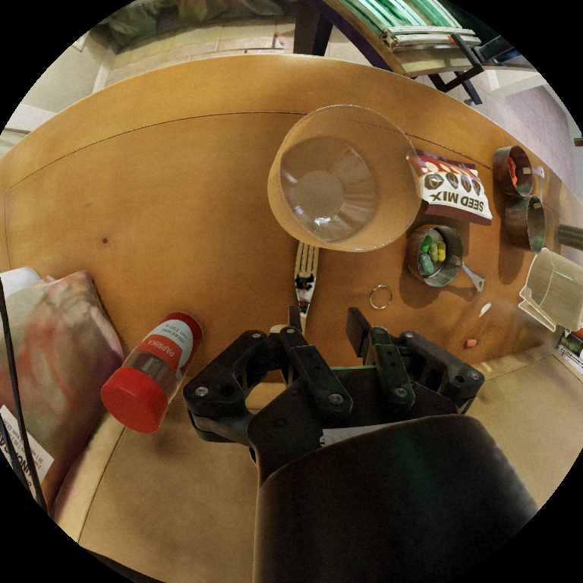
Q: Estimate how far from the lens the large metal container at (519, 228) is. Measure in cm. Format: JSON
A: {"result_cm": 18}
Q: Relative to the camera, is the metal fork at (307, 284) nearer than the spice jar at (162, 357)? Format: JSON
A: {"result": false}
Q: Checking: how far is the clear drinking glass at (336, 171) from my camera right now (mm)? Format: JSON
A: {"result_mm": 184}
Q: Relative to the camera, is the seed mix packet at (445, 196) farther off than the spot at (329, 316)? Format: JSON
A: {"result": false}
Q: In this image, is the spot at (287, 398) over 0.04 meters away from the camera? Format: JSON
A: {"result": true}
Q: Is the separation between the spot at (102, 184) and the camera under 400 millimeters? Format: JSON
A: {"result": true}
